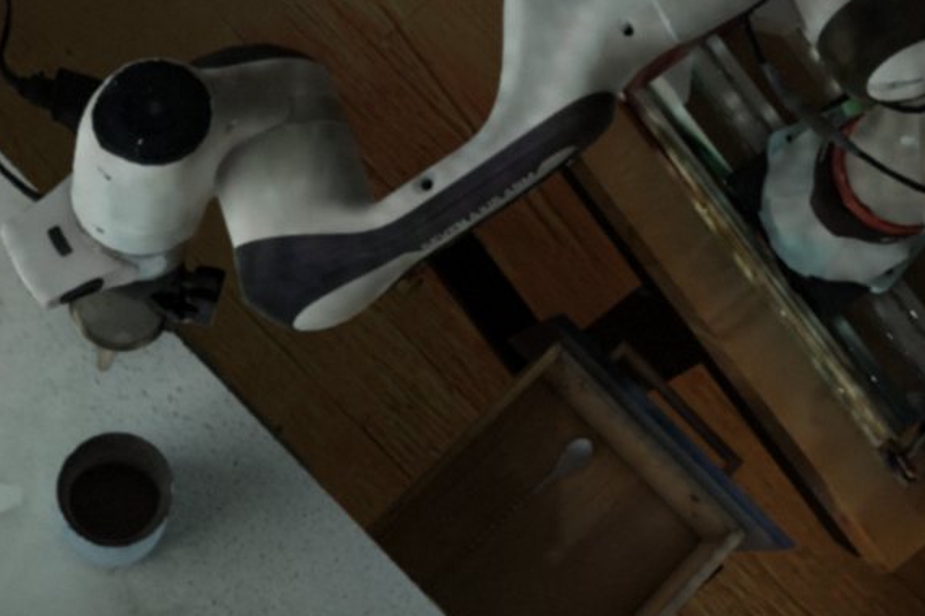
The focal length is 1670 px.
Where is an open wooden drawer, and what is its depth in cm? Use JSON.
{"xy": [624, 517], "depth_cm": 171.1}
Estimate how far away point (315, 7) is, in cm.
243.9
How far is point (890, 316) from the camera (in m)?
1.637
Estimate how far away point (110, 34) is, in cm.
237.0
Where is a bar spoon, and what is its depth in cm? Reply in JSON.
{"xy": [577, 448], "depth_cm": 171.5}
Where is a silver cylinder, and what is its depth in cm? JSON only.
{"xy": [107, 522], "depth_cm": 131.1}
